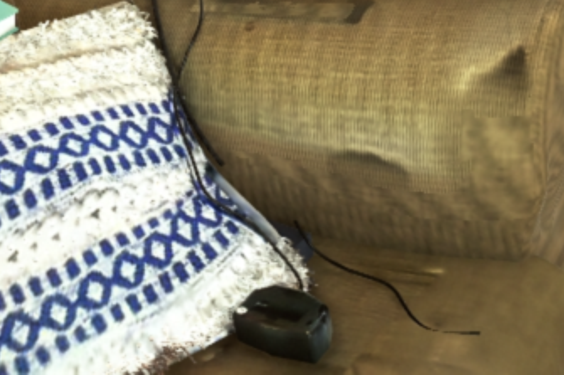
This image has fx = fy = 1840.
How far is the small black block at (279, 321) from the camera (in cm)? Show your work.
Real size ≈ 9.7 cm
Edge pixels: (234, 311), (331, 333)
Size in the image = sqrt((331 - 234)^2 + (333 - 311)^2) = 99 px
Depth = focal length * real size / size in the image = 1840 * 9.7 / 99 = 180.3 cm
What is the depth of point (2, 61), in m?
1.831
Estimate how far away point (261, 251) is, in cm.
184.3
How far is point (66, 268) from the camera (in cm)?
174.2
